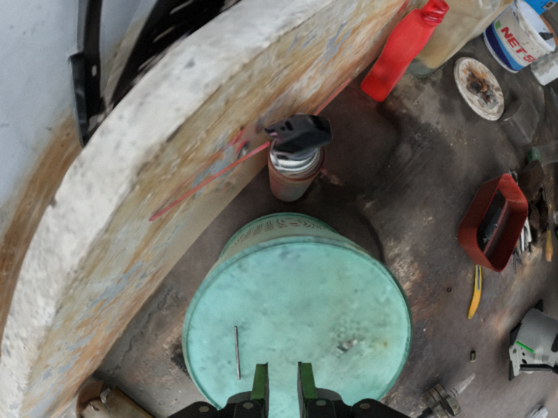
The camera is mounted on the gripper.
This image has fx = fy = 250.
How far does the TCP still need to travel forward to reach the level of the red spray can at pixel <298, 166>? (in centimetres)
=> Along the gripper's pointing direction, the red spray can at pixel <298, 166> lies ahead of the fingertips by 9.9 cm.
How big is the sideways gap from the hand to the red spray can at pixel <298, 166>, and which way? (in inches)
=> In the left-right direction, the red spray can at pixel <298, 166> is displaced from the claw by 0.6 in to the right.
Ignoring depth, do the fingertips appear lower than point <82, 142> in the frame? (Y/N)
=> Y.
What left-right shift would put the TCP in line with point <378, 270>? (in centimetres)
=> For the fingers to line up with point <378, 270>, the hand should shift 7.3 cm to the right.
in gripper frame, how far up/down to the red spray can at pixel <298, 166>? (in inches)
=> For the arm to point straight at the red spray can at pixel <298, 166>, its up/down shift in the gripper's own frame is 5.9 in up.
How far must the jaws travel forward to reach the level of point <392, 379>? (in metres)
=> The along-axis distance from the fingertips to point <392, 379> works out to 0.046 m.
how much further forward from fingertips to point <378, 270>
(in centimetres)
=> Measured along the approach axis, the fingertips are short of point <378, 270> by 4.5 cm.
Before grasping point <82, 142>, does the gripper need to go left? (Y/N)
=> Y
